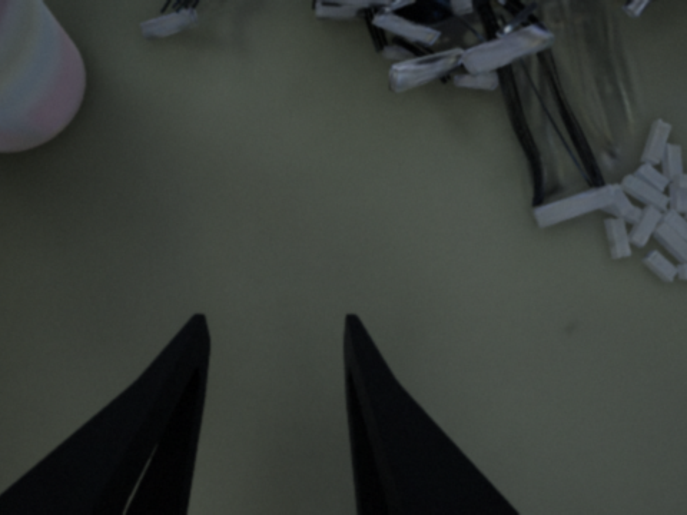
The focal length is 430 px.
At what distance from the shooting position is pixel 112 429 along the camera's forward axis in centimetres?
7.6

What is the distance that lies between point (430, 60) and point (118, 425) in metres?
0.200

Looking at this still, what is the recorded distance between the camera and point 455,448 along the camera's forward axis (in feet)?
0.257

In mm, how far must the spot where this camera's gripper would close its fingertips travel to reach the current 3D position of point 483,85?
179

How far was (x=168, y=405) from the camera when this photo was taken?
9.2cm

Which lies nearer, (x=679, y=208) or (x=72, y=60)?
(x=72, y=60)

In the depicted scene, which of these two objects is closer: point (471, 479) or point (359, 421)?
point (471, 479)

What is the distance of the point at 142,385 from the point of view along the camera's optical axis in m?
0.089

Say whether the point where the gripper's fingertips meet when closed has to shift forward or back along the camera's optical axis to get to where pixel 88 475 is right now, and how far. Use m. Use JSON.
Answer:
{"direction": "back", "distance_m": 0.062}

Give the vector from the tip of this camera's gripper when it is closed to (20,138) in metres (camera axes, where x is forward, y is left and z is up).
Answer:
(0.070, 0.141, 0.081)

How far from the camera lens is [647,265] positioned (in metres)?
0.246

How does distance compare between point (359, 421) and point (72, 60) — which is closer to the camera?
point (359, 421)

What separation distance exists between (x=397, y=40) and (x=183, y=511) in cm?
22.8

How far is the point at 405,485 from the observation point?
0.070 metres

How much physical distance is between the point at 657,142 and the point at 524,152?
7.7cm

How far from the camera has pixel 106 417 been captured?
0.079 metres

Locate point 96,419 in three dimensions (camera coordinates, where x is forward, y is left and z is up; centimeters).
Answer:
(7.8, 4.8, -3.2)

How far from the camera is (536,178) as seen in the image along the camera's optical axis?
240 mm

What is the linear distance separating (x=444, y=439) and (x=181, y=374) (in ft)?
0.201

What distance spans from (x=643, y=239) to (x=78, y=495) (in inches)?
10.79

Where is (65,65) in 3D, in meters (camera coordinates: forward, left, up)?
(0.197, 0.137, 0.095)

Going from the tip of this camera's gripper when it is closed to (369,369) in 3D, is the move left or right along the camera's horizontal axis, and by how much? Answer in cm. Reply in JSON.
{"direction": "right", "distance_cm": 2.7}

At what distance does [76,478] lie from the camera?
0.216ft

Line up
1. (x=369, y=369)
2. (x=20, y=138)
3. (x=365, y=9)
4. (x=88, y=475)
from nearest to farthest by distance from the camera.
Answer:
(x=88, y=475), (x=369, y=369), (x=20, y=138), (x=365, y=9)

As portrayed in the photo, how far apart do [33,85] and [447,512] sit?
8.91 inches

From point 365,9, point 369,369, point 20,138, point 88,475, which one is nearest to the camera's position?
point 88,475

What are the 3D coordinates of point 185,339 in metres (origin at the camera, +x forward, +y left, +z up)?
(0.107, 0.041, -0.021)
